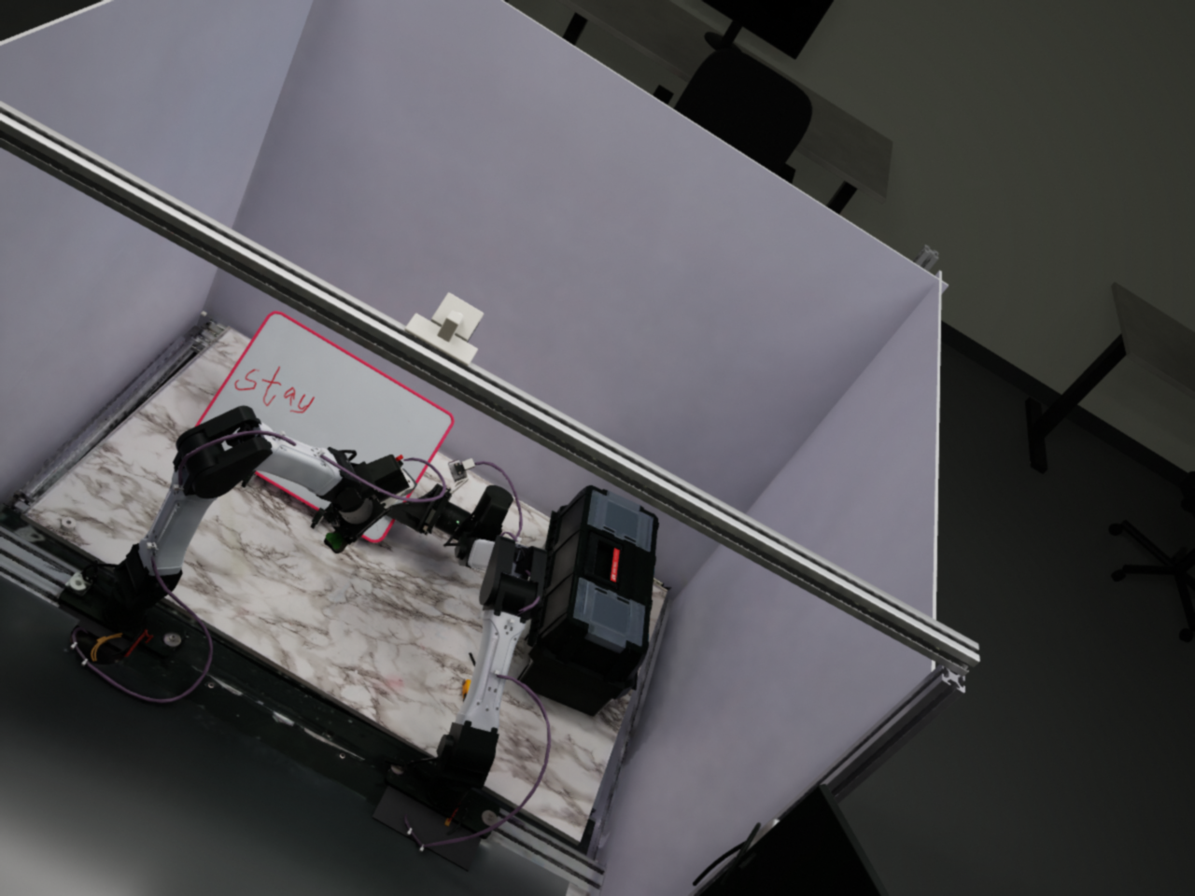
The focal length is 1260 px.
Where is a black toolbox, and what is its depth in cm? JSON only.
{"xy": [586, 598], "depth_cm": 231.9}
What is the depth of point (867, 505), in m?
1.946
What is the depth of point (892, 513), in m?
1.823
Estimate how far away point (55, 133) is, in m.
1.239
